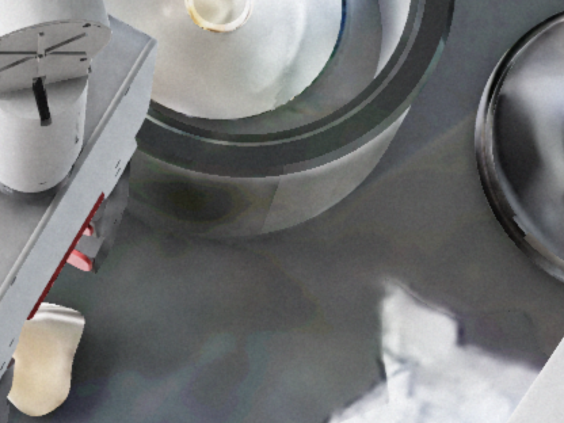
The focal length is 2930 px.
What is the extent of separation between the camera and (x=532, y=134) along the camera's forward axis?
1.793 m

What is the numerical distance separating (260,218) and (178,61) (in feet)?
0.344

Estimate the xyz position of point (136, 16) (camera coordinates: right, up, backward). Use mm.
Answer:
(-86, 115, -1739)

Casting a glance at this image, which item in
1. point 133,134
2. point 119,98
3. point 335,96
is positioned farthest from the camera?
point 335,96

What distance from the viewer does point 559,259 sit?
177.8 centimetres

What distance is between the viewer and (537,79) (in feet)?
5.925

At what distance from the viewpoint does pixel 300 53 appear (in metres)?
1.742

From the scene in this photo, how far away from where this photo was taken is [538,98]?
1.801 meters

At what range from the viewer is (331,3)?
69.04 inches

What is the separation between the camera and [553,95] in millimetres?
1801

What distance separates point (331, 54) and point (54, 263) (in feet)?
1.104

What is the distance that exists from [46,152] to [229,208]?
40.4 centimetres

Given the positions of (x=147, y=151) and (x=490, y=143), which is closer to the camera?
(x=147, y=151)

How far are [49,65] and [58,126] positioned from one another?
0.042 m

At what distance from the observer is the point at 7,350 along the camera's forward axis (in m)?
1.467

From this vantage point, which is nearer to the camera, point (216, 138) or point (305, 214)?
point (216, 138)

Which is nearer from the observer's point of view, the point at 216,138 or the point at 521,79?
the point at 216,138

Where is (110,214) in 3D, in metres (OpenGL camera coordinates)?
(-0.093, -0.002, -1.594)

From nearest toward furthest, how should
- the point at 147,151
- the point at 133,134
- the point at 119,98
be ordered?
the point at 119,98 → the point at 133,134 → the point at 147,151

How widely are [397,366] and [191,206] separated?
161 mm

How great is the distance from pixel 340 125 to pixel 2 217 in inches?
12.48

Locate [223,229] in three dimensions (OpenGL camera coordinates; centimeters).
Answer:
(-3.5, -1.1, -175.1)

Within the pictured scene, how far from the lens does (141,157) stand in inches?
64.91
